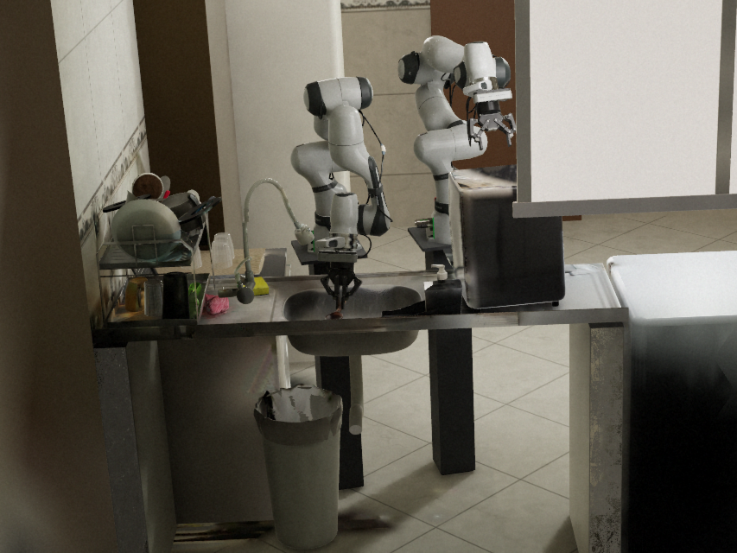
- Checking: how far is the spot at x=152, y=97 from my camera right now? A rough figure will do. Answer in a sentence.
- The camera's distance to the spot at x=152, y=97 comes out to 17 ft.
- Please report the distance between the lens and the tap at x=302, y=238. A rough figure will do. Answer in a sentence.
- The estimated depth of the tap at x=302, y=238 from the camera is 14 ft.
- What's the depth of the pale round dish at x=135, y=217 in this frame? A rough figure will do. Answer in a sentence.
- From where the picture was taken, the pale round dish at x=135, y=217 is about 14 ft away.
